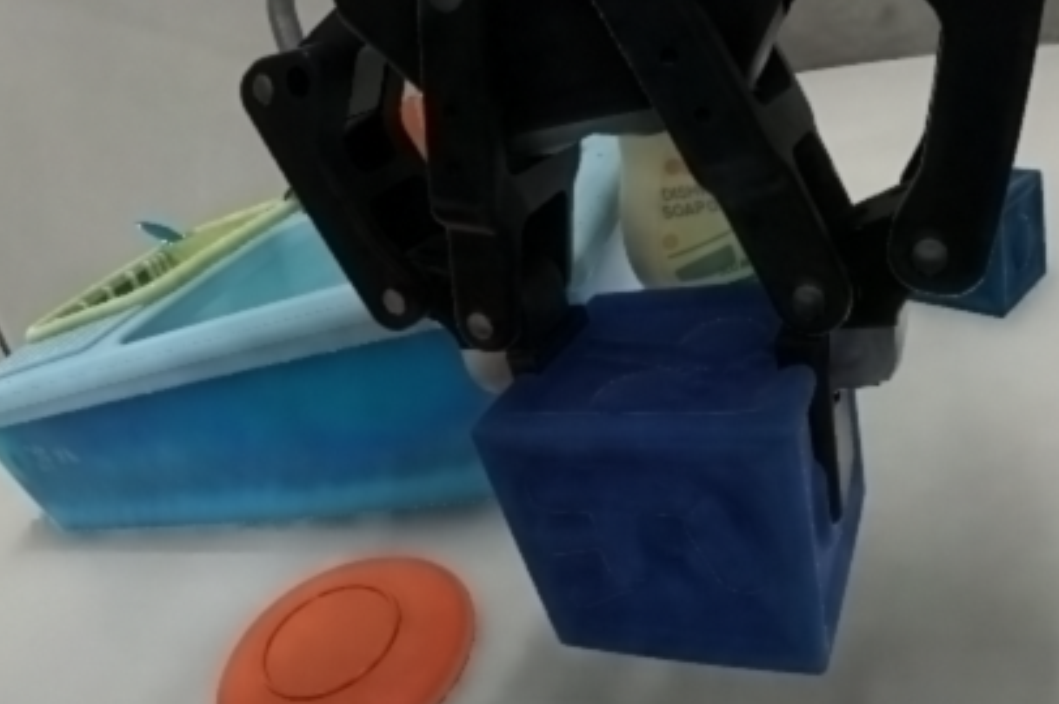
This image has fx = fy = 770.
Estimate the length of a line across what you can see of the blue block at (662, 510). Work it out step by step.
True span ≈ 7.2 cm
Edge pixels: (648, 656), (685, 287)
Span in pixels = √((685 - 648)² + (656 - 287)²) = 371 px
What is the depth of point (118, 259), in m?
0.682
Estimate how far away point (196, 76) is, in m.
0.773
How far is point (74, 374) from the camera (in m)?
0.265
